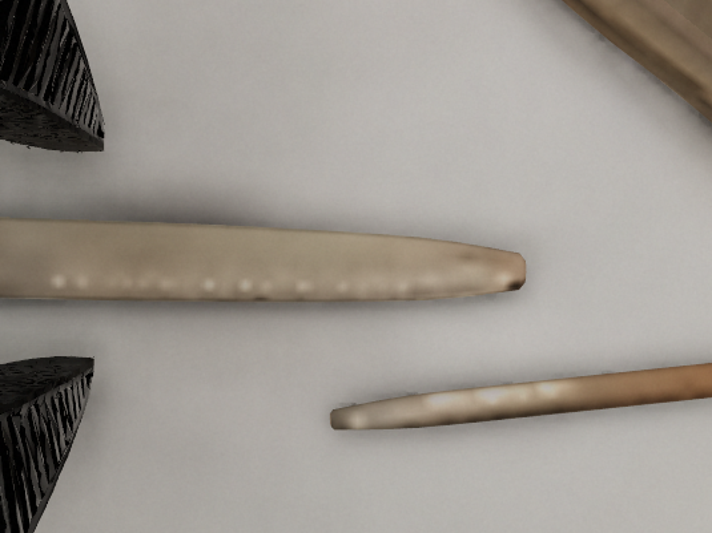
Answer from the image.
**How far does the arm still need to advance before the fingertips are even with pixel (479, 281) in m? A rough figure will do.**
roughly 0.03 m

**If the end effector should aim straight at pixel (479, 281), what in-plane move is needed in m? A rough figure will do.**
right 0.08 m, down 0.01 m

